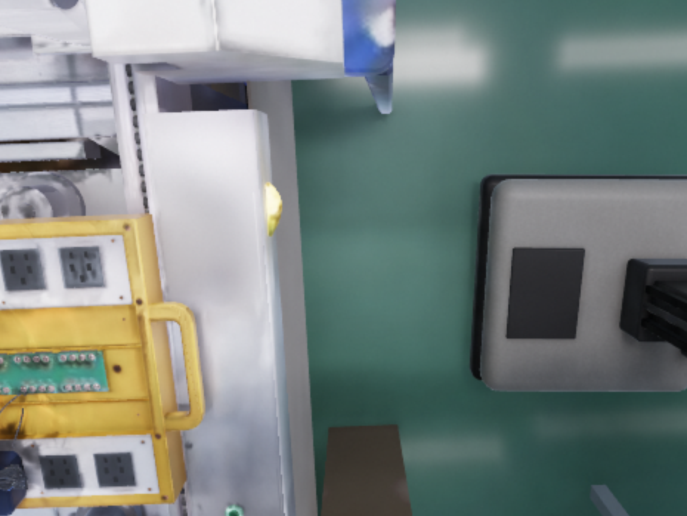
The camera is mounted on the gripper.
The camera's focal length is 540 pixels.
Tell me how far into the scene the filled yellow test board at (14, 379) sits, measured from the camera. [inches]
Depth: 21.5 inches.
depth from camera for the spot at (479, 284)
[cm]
I'd say 123.7 centimeters.
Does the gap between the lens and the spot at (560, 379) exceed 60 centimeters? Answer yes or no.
yes
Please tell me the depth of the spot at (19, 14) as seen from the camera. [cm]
Depth: 55.7 centimeters.
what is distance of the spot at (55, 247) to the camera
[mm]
515 millimeters.
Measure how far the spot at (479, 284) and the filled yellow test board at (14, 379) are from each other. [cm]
Looks like 94.8 centimeters.
